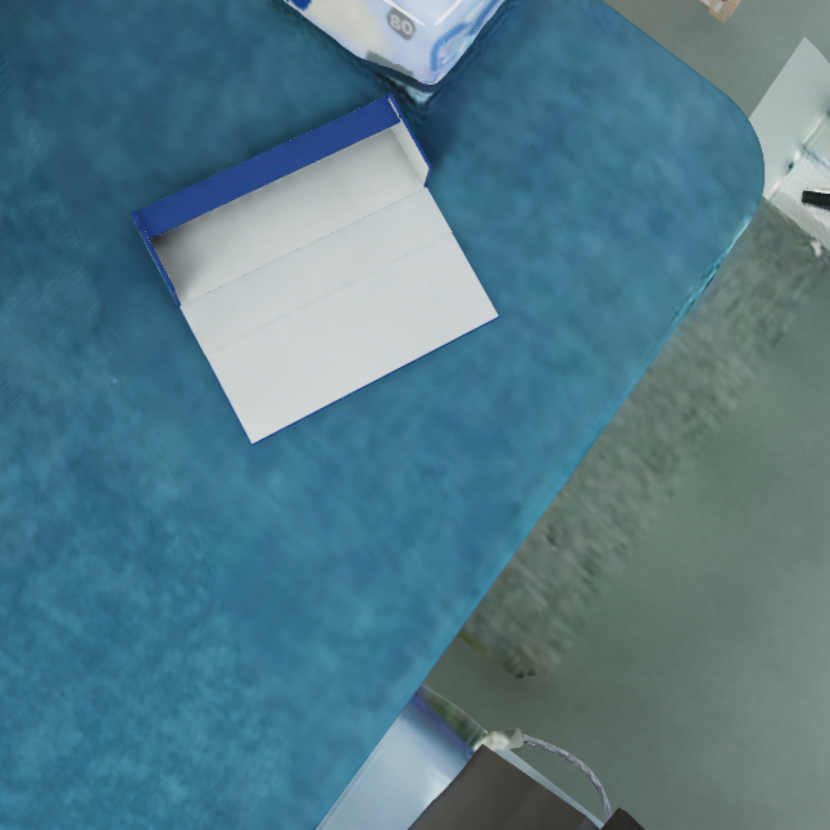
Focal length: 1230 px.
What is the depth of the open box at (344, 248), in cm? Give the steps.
Actual size ≈ 15.9 cm
Edges: (190, 329), (435, 202)
Size in pixels = √((435 − 190)² + (329 − 202)²) = 276 px
Depth = focal length × actual size / size in pixels = 1230 × 15.9 / 276 = 70.9 cm
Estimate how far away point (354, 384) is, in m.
0.689
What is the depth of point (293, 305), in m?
0.694
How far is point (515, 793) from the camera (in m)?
0.822
